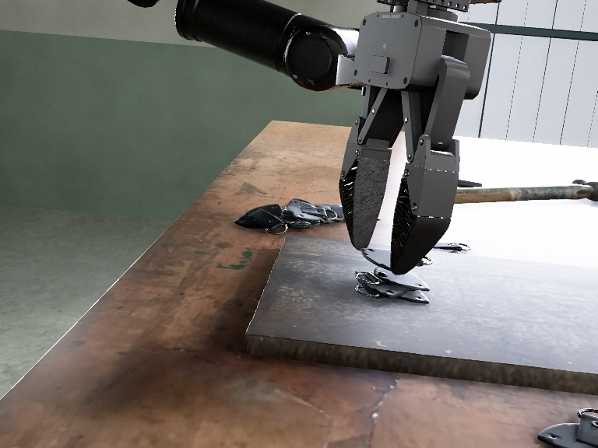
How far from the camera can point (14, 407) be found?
34.7 centimetres

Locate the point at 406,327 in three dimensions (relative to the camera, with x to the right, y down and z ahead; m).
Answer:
(0.071, 0.068, 0.447)

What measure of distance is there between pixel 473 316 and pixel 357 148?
14.6 centimetres

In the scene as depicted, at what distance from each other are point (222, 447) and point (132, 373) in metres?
0.088

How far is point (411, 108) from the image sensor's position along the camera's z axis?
0.444 meters

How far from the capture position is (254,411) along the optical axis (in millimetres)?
362

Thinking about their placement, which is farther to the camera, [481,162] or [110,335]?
[481,162]

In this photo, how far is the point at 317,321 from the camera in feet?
1.462

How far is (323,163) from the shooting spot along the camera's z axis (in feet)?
3.595

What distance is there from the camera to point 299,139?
1.332 meters

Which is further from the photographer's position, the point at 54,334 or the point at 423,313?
the point at 54,334

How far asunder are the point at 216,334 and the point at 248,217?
274 millimetres

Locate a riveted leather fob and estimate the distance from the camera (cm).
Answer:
[409, 279], 50.4 cm

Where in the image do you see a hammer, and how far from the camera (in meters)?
(592, 188), 0.956 meters

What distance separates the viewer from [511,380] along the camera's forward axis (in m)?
0.409

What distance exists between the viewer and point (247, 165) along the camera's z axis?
1032mm

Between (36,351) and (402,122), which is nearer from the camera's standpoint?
(402,122)

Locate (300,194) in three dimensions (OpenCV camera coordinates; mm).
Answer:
(2, -37, 867)

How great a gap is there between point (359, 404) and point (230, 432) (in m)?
0.076
